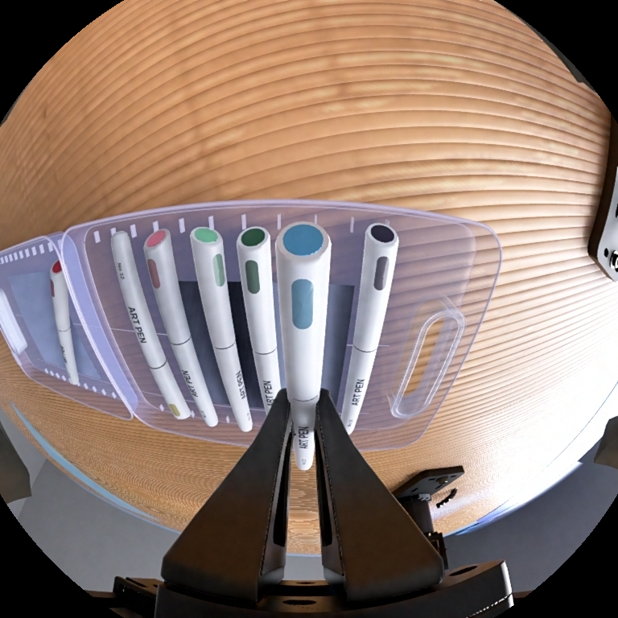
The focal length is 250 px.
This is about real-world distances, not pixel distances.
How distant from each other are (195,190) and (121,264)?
0.160ft

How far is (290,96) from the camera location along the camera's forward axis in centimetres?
6.9

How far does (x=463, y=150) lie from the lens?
0.075m

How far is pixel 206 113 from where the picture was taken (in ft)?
0.235

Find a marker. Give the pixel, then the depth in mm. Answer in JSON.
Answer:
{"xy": [122, 259], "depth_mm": 91}

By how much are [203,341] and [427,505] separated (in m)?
0.348

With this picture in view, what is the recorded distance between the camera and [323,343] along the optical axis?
7.0cm

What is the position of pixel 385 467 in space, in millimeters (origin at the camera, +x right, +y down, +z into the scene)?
(77, 161, 208)

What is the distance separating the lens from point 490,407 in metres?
0.161

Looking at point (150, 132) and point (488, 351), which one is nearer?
point (150, 132)

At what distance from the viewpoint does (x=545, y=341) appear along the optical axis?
0.413 ft

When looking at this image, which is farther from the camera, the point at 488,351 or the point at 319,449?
the point at 488,351

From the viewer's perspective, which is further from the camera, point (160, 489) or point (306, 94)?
point (160, 489)

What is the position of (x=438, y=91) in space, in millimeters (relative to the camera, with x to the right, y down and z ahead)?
(53, -89, 63)

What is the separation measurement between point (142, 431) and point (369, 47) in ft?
1.093

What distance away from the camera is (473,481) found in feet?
0.897

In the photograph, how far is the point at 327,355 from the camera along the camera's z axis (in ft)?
0.418

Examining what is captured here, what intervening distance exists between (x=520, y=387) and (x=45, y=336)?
0.427 metres
